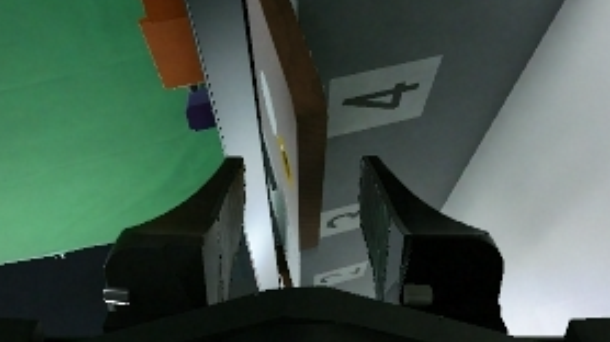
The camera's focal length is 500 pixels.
### Depth reading at the spot at [371, 73]? Round it. Write numbers in words.
twenty centimetres

### Is the spot at [446, 47] less than 44 centimetres from the camera?
yep

### depth from camera for the spot at [409, 16]
Round it. Write numbers in words.
eighteen centimetres

### For this photo, is the spot at [152, 18] or the spot at [62, 36] closer to the camera?
the spot at [152, 18]

### Can you tell me whether the spot at [551, 277] or the spot at [64, 86] is closer to the camera?
the spot at [551, 277]

### What's the spatial distance between the spot at [152, 18] and the spot at [409, 16]? Round it. Write numbers in words.
thirteen centimetres

